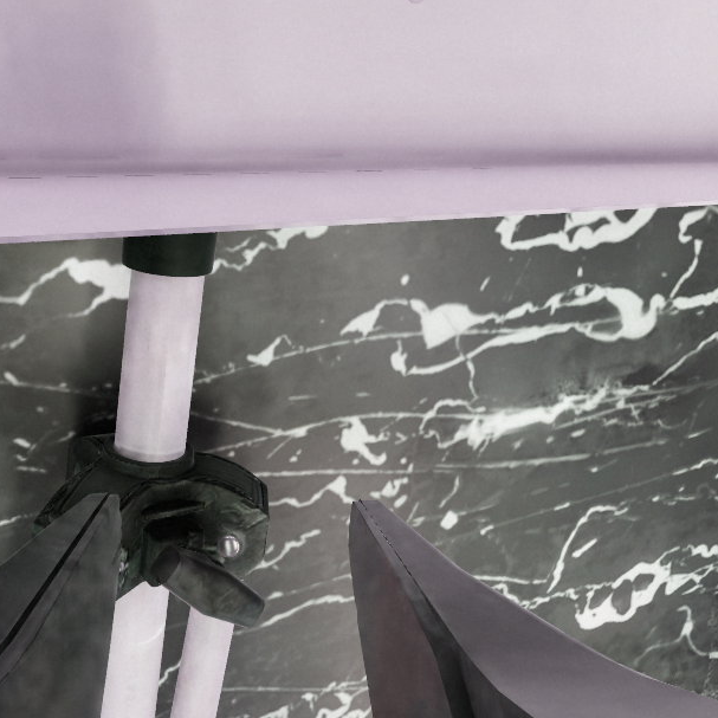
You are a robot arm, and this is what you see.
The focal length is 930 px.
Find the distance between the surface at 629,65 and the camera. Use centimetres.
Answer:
24.7 centimetres
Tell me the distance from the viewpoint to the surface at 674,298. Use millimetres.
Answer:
350 millimetres
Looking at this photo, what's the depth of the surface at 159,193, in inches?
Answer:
6.5 inches
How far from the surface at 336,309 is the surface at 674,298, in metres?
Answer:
0.132 metres
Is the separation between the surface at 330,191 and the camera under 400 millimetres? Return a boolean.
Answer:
True
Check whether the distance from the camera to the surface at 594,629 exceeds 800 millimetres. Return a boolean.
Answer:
False
